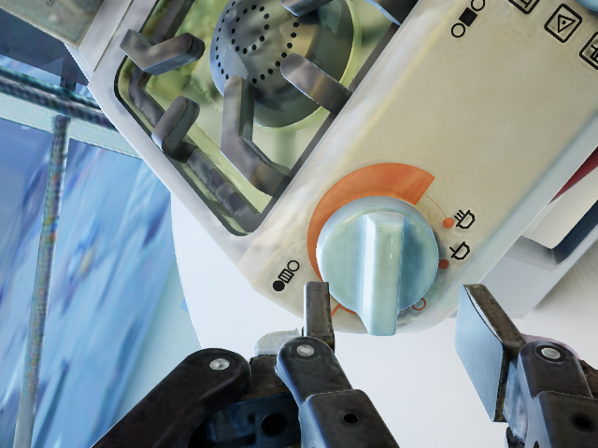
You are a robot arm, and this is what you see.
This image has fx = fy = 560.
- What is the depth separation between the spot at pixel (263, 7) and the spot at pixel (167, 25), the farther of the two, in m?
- About 0.042 metres.
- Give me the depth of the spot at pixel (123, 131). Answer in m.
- About 0.258 metres.
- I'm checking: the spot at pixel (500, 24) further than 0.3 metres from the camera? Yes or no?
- No.
